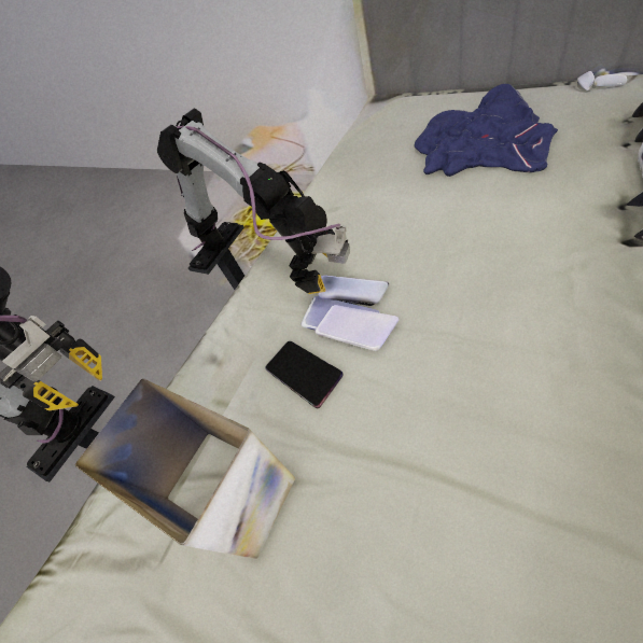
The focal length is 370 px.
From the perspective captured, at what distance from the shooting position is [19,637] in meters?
0.656

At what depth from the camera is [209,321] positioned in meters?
1.641

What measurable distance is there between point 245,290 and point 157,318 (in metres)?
0.909

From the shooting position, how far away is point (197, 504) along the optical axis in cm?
70.8

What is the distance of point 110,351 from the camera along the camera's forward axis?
1691 millimetres

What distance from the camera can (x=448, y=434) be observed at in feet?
2.187

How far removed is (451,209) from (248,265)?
1.064 m

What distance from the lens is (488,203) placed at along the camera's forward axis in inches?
38.59

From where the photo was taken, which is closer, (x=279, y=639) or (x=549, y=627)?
(x=549, y=627)

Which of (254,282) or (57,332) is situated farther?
(254,282)

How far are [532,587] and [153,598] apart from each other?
581 mm

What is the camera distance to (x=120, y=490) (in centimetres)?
55.1

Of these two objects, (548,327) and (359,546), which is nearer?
(359,546)

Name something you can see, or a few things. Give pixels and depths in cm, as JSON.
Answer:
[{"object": "brown container", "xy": [147, 451], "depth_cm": 66.3}, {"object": "blue phone", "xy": [312, 317], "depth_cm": 89.4}, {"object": "pale lavender phone", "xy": [374, 325], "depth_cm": 82.3}, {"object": "navy shirt", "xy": [472, 145], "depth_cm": 109.5}, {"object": "black phone", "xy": [291, 371], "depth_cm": 82.1}]

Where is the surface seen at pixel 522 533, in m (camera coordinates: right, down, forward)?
(0.291, 0.304, 0.561)

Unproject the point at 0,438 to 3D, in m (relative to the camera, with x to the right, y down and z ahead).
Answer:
(-1.322, 0.478, 1.552)

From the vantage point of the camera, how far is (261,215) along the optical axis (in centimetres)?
75.2

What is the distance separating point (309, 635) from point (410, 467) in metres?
0.277
